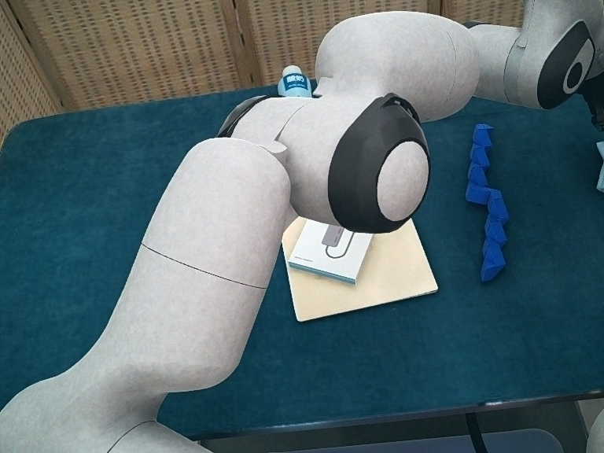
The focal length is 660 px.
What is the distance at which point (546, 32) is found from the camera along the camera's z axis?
795 millimetres

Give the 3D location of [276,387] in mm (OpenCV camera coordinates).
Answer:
(-36, 229, 946)

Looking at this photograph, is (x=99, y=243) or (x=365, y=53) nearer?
(x=365, y=53)

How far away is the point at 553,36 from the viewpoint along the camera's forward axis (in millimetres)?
795

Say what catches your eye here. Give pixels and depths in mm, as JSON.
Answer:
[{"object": "blue snake puzzle", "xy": [499, 211], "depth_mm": 1036}]

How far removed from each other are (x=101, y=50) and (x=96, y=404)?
4.324 ft

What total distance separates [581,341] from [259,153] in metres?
0.625

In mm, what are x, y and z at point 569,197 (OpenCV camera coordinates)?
(435, -47, 1079)

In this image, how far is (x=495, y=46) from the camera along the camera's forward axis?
2.747 ft

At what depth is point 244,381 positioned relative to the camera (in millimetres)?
958

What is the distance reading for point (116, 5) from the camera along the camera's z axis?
1.564 meters

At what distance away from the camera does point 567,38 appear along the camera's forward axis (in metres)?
0.797

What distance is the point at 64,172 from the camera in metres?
1.259

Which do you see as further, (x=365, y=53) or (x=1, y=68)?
(x=1, y=68)

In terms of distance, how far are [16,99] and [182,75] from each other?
0.429 meters

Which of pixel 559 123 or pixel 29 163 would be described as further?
pixel 29 163

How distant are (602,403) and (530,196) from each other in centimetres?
76.4

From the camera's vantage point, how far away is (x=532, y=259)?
1018 millimetres
